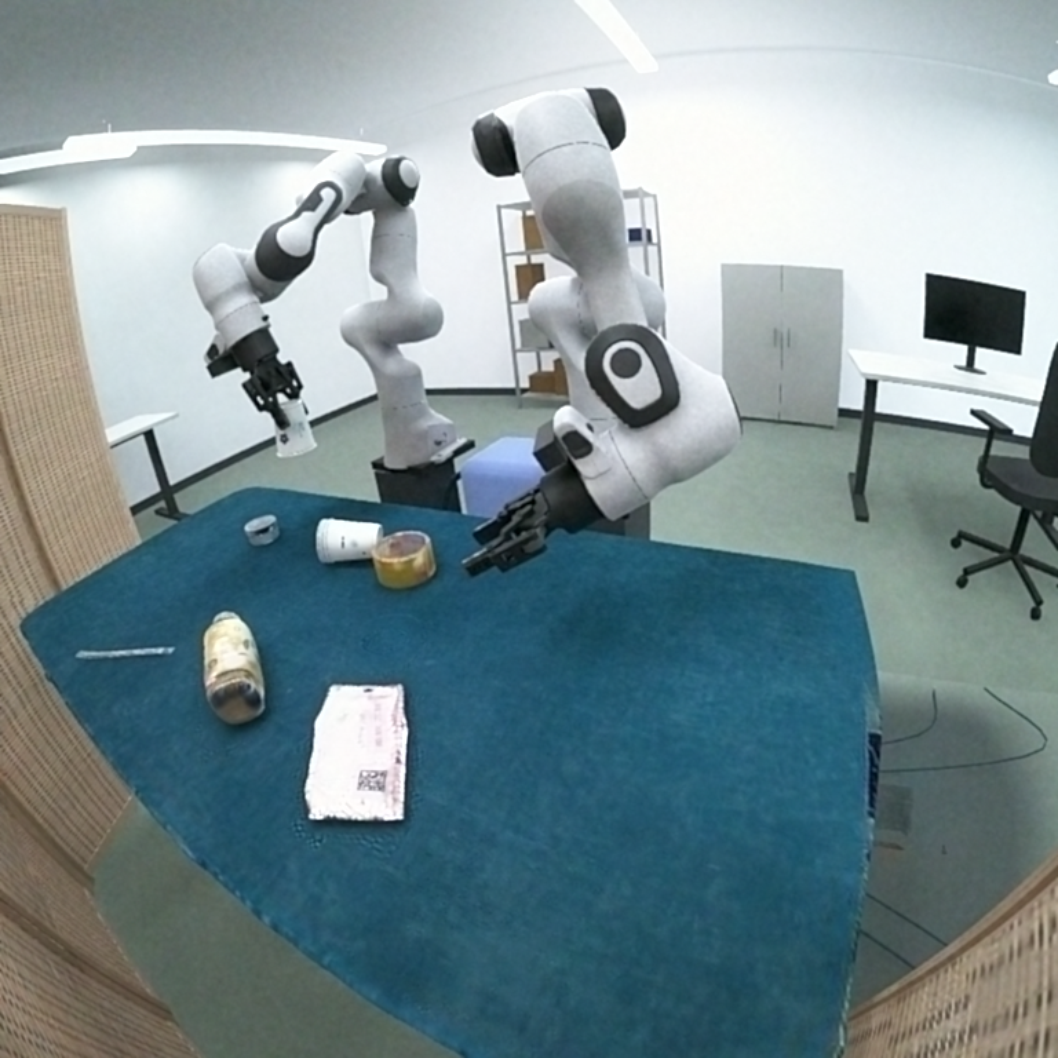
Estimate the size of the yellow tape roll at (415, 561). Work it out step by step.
Physical size: about 8.9 cm
Edge pixels: (374, 567), (432, 552)
Size in pixels = sqrt((432 - 374)^2 + (567 - 552)^2) = 60 px
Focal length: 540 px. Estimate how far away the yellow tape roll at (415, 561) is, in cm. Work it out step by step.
Distance from the camera = focal length * physical size / size in pixels = 540 * 8.9 / 60 = 80.1 cm
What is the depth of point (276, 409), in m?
0.794
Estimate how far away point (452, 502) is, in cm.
131.9
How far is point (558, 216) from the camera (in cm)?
51.9
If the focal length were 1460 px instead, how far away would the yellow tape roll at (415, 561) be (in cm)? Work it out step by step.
Distance from the camera = focal length * physical size / size in pixels = 1460 * 8.9 / 60 = 216.6 cm
